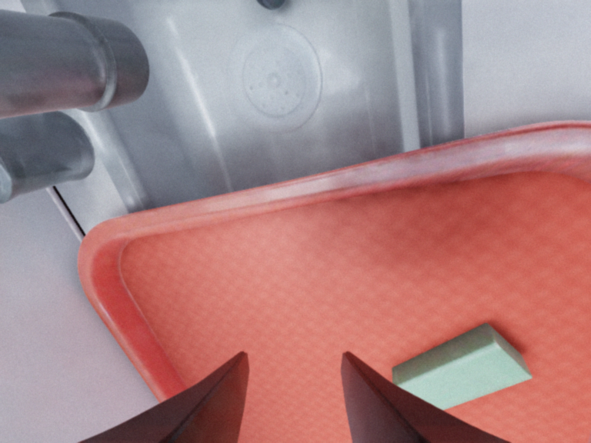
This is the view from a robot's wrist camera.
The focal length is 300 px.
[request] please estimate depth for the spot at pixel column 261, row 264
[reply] around 17.1 cm
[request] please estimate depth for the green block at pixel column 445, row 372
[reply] around 15.7 cm
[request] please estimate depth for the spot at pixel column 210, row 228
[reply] around 16.8 cm
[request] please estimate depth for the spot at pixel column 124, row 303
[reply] around 20.8 cm
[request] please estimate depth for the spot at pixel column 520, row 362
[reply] around 14.8 cm
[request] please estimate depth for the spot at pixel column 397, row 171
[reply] around 11.7 cm
